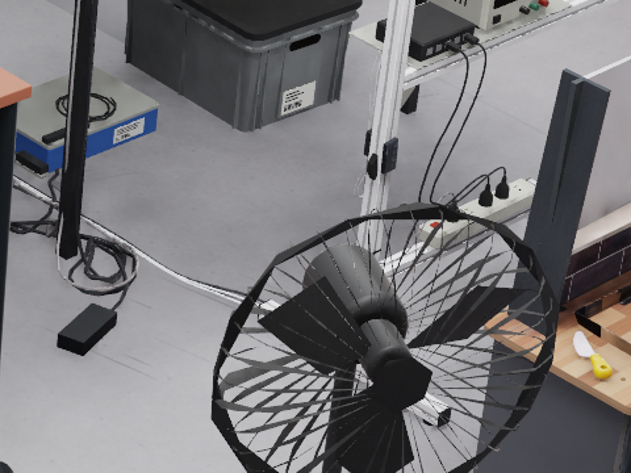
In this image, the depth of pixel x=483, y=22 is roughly five hundred six centimetres.
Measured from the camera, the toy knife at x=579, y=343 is four hundred thirty-seven centimetres away.
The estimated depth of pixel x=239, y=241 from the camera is five hundred fifty-six centimetres.
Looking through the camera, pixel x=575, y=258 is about four hundred forty-three centimetres away.
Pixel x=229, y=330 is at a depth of three hundred thirty-two centimetres.
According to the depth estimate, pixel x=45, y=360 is five hundred fifteen centimetres from the camera.
